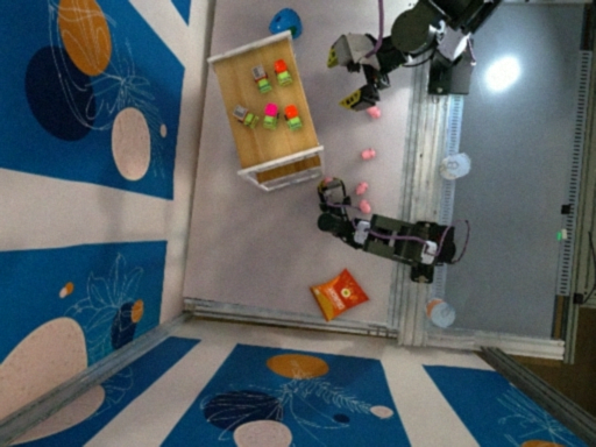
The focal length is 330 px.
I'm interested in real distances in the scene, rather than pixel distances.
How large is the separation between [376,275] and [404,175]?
1.149 feet

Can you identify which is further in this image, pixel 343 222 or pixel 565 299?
pixel 565 299

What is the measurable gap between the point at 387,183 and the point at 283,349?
2.082ft

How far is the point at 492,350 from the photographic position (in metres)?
1.05

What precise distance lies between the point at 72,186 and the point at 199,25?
798 millimetres

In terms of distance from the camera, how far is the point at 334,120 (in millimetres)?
1136

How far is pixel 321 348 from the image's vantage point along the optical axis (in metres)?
1.05

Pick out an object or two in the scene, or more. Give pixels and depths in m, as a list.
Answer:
- furniture [268,165]: 0.781 m
- packet [331,300]: 1.098 m
- container [435,311]: 1.032 m
- toy car [283,75]: 0.771 m

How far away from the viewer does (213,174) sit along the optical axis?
1.17 metres

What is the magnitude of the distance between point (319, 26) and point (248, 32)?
0.820 feet

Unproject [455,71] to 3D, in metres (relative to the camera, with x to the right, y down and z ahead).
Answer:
(0.518, -0.499, 1.088)

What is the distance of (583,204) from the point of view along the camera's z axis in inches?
42.01

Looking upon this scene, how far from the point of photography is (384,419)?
0.67 metres

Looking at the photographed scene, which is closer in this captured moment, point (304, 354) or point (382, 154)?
point (304, 354)

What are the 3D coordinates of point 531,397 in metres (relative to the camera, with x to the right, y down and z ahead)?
(0.572, 0.426, 0.811)

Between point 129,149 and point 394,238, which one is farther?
point 129,149

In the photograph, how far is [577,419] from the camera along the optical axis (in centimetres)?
69.1

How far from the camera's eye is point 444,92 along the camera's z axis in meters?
1.08
